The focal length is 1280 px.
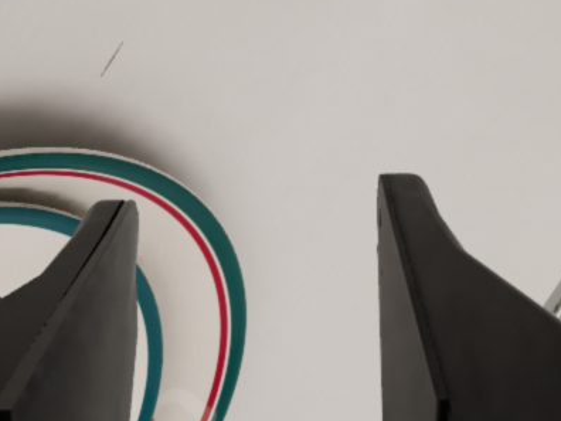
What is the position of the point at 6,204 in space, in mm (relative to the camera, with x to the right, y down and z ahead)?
(-69, -1, 325)

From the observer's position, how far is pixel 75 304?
13.0cm

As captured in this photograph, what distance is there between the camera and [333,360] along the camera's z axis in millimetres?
510

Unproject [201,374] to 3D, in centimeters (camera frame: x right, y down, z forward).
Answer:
(-2.6, 5.4, 42.6)

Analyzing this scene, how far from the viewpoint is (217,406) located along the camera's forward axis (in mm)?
433

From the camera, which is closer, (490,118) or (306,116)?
(306,116)

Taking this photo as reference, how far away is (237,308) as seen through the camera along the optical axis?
0.410 metres

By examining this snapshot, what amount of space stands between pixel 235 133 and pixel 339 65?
0.043 m

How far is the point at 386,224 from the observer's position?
0.154 metres

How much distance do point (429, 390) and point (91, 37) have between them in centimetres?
25.0

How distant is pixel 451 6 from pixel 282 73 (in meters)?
0.073

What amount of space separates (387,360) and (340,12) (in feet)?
0.870

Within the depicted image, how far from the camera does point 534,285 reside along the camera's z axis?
1.913 ft

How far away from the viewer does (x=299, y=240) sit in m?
0.454

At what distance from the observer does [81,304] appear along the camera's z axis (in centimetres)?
13.2

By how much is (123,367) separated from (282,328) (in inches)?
12.68

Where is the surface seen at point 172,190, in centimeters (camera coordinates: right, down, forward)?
(-3.1, -0.6, 36.2)

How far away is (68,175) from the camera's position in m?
0.338

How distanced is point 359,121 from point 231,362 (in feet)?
0.303
